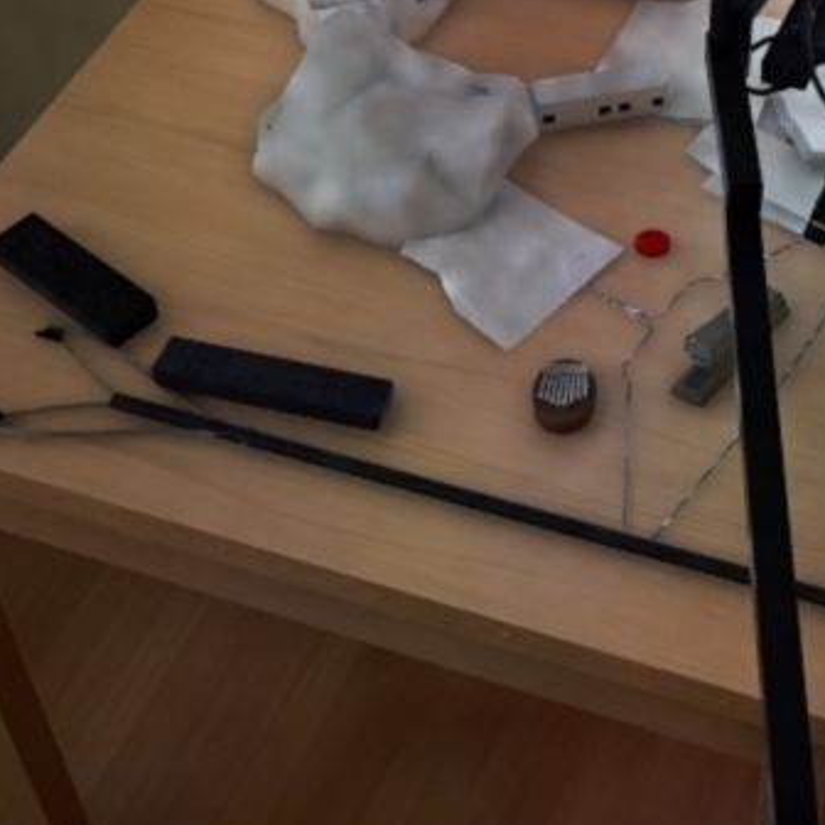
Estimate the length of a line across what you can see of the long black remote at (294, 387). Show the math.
Real size ≈ 19.7 cm
Endpoints: (157, 359), (390, 407)
Size in pixels = √((390 − 157)² + (407 − 359)²) = 238 px
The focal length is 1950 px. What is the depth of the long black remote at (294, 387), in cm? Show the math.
Depth = focal length × real size ÷ size in pixels = 1950 × 19.7 ÷ 238 = 161.4 cm
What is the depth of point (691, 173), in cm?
178.2
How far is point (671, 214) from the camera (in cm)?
174.8
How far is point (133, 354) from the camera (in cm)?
163.2
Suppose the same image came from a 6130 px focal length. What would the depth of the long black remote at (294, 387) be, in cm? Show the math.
Depth = focal length × real size ÷ size in pixels = 6130 × 19.7 ÷ 238 = 507.4 cm
